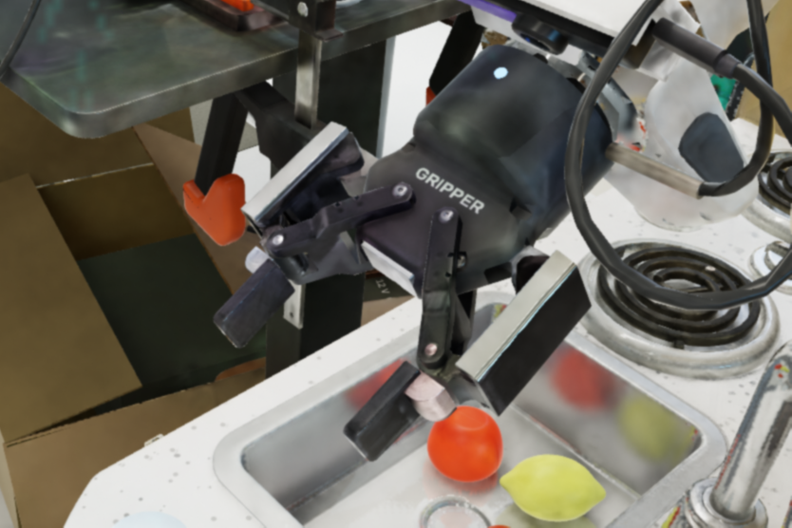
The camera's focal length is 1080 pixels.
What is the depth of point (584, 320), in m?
0.688
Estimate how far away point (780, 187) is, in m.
0.810
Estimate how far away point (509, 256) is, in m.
0.414
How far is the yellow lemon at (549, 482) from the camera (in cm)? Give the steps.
Real span ≈ 4.4 cm
Edge pixels: (529, 457), (577, 518)
Apparent span = √((577 − 529)² + (518 − 457)²) = 78 px
Depth = focal length × real span ÷ apparent span = 1080 × 4.4 ÷ 78 = 60.9 cm
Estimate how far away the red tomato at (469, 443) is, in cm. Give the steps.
Real span ≈ 4.7 cm
Edge pixels: (435, 468), (497, 424)
Apparent span = √((497 − 435)² + (468 − 424)²) = 76 px
Depth = focal length × real span ÷ apparent span = 1080 × 4.7 ÷ 76 = 66.8 cm
